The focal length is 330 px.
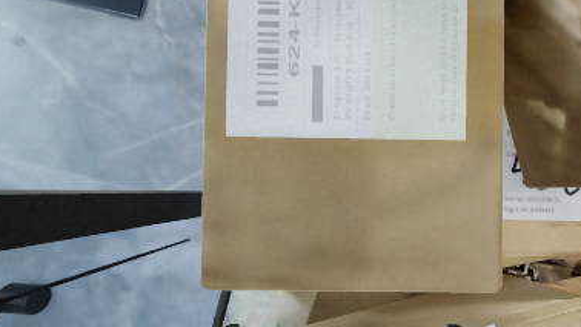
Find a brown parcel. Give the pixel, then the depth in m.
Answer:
(302, 149), 0.103 m

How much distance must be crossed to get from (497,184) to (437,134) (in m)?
0.025

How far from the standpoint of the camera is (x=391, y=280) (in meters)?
0.094

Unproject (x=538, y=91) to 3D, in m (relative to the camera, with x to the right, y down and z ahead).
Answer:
(0.122, -0.036, 0.140)

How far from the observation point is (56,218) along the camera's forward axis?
331 millimetres

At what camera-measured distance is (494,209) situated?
89 millimetres

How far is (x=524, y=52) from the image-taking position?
0.146 m

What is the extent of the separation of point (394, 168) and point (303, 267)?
1.64 inches

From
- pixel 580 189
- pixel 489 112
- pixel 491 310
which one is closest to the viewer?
pixel 489 112

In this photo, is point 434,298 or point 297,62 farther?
point 434,298

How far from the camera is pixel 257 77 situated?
0.107 meters

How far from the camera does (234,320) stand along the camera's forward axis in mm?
460

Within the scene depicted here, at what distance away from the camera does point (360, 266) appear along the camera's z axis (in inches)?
3.79

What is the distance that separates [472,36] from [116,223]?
1.321 feet

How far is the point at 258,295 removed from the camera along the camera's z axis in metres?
0.456

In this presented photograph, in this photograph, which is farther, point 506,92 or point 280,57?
point 506,92

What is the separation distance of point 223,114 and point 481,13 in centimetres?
8.7

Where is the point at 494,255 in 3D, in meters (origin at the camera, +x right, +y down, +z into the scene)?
(0.063, 0.028, 0.088)
